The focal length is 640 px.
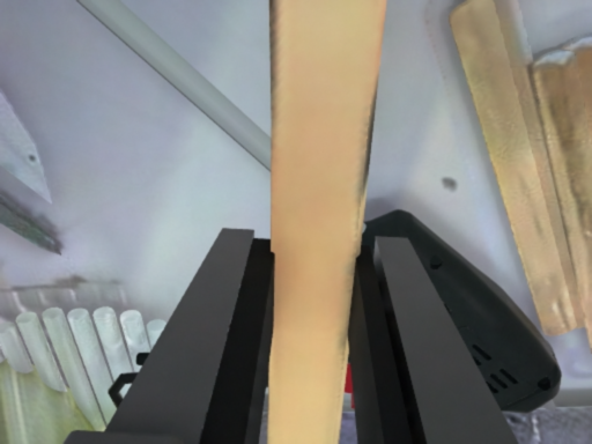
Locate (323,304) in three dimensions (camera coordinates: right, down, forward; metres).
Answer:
(0.003, 0.010, 0.080)

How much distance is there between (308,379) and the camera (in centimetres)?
8.8

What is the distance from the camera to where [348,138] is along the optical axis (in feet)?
0.219

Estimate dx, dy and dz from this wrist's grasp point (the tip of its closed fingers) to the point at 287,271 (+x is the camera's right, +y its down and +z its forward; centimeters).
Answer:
(-0.3, -0.2, -0.5)

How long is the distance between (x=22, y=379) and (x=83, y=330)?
0.035 meters

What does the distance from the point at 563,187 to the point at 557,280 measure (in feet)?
0.118

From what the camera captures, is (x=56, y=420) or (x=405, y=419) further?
(x=56, y=420)

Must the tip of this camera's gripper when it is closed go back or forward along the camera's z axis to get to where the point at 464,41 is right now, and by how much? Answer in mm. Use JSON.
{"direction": "forward", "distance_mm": 80}

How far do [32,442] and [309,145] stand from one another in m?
0.195

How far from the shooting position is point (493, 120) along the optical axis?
0.176 metres

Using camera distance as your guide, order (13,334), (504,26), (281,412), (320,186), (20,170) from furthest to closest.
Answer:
(13,334) > (20,170) > (504,26) > (281,412) > (320,186)

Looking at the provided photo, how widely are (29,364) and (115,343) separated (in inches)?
1.48

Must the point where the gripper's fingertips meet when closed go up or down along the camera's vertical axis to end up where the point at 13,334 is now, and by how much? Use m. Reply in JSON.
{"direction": "down", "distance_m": 0.031}

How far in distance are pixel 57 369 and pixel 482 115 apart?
0.174m

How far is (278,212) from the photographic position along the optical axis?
73 millimetres

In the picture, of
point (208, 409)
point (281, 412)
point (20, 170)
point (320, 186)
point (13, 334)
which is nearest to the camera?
point (208, 409)

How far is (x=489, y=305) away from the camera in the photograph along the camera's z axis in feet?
0.638

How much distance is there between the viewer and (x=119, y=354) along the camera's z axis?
0.229 meters

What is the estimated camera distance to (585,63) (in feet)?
0.548

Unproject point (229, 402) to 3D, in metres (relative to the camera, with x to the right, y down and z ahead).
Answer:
(-0.005, 0.013, 0.048)

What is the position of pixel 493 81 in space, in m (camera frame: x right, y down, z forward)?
(0.052, -0.037, 0.169)

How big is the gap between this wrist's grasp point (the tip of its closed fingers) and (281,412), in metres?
0.022

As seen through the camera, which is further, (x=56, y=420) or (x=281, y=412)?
(x=56, y=420)

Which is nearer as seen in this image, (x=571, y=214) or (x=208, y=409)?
(x=208, y=409)

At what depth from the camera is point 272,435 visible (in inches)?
3.76

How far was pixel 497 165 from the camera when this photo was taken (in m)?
0.184

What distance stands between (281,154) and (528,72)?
0.403 feet
